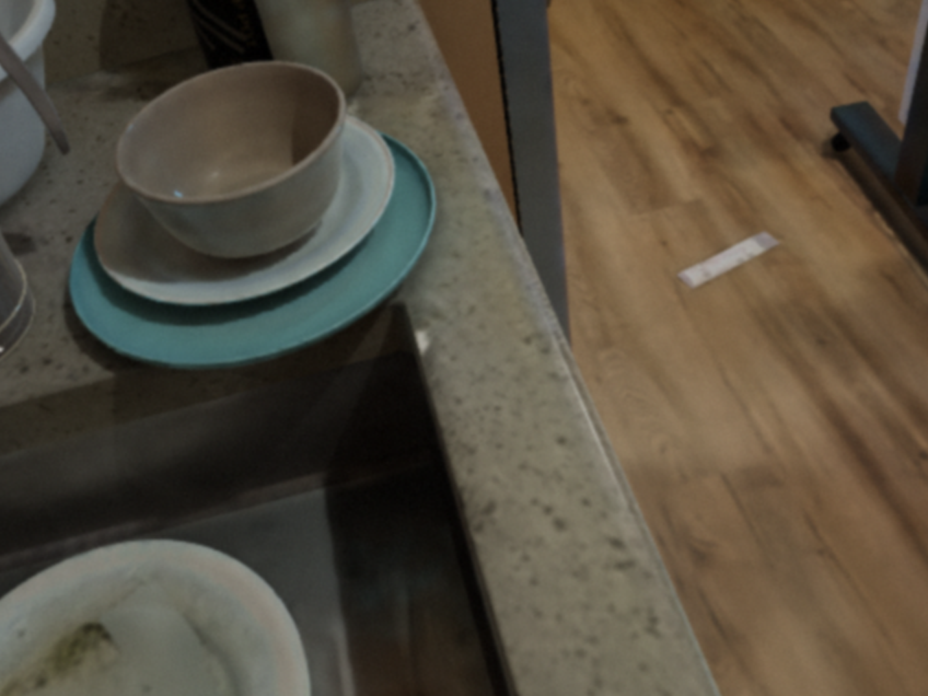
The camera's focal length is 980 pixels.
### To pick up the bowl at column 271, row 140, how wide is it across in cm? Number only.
15.3

